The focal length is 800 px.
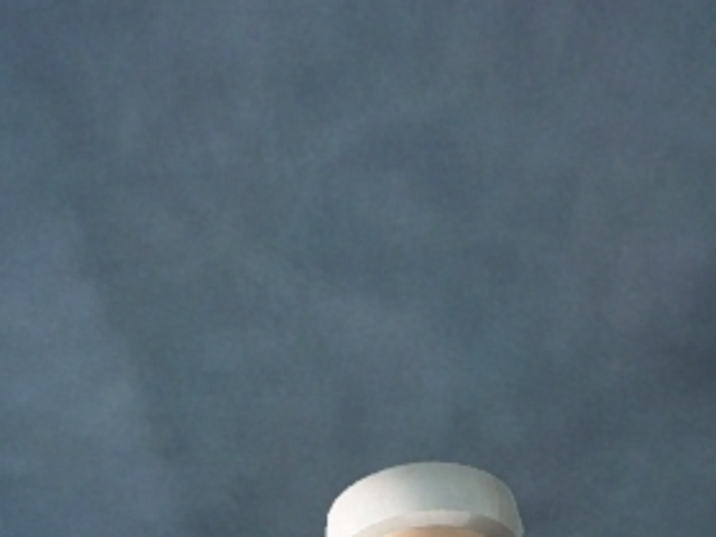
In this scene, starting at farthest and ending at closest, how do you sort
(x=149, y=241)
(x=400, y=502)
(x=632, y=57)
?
1. (x=149, y=241)
2. (x=632, y=57)
3. (x=400, y=502)

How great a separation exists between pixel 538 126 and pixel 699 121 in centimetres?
3.1

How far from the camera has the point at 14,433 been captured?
0.627ft

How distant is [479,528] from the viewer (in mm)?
126

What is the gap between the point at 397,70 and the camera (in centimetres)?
14.9

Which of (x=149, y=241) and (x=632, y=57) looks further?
(x=149, y=241)

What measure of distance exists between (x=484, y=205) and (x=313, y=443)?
7.1cm

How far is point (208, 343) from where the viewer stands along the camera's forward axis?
0.583 feet

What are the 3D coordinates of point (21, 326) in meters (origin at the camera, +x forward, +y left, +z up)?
(0.178, 0.073, -0.013)

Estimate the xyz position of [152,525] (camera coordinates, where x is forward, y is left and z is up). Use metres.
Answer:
(0.203, 0.051, -0.064)

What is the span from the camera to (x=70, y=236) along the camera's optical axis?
168 mm

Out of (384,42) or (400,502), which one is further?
(384,42)

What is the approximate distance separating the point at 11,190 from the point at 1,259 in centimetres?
1.6

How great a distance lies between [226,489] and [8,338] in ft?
0.20

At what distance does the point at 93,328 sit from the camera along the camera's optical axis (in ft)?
0.58

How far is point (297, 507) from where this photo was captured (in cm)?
19.8

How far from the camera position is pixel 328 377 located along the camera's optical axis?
7.10 inches

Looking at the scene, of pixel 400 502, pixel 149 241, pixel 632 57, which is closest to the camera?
pixel 400 502

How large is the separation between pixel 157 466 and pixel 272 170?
82mm

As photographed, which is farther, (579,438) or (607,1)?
(579,438)

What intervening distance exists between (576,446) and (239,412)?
79mm

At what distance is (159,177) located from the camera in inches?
6.34

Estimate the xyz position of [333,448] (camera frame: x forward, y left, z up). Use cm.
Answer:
(18.9, 0.6, -4.3)
